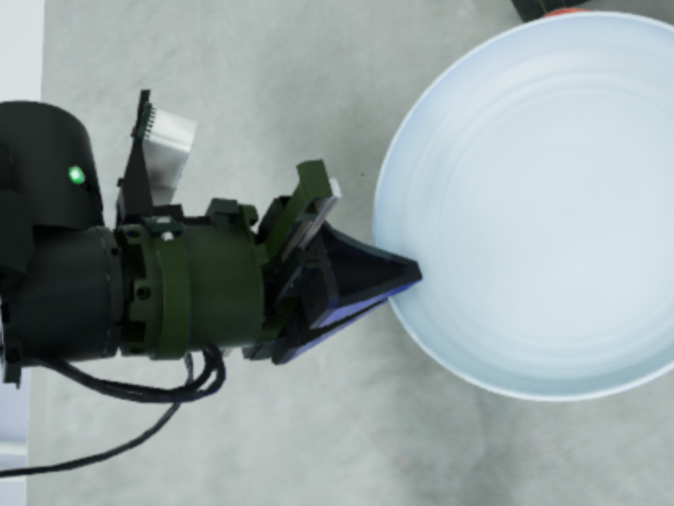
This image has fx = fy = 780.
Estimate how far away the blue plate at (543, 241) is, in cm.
39.9
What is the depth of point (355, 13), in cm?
59.9
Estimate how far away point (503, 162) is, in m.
0.418
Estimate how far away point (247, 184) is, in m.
0.609
